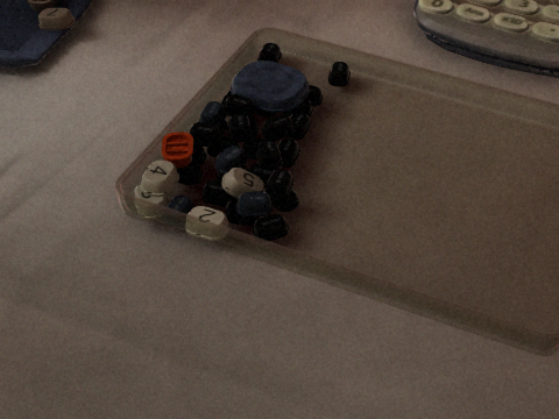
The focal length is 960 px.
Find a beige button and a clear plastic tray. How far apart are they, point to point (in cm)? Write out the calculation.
Beige button: at (65, 21), depth ≈ 31.3 cm
Clear plastic tray: at (478, 177), depth ≈ 27.2 cm
Offset across the image ≈ 14.1 cm
Depth offset = 31.3 − 27.2 = 4.1 cm
Straight-line distance = √(offset across the image² + depth offset²) = √(14.1² + 4.1²) = 14.7 cm
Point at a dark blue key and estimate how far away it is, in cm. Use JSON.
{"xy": [231, 157], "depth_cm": 26.1}
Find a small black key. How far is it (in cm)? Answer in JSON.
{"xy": [195, 175], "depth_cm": 26.3}
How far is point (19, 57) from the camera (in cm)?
29.9
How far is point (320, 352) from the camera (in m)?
0.228
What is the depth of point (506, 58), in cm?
31.3
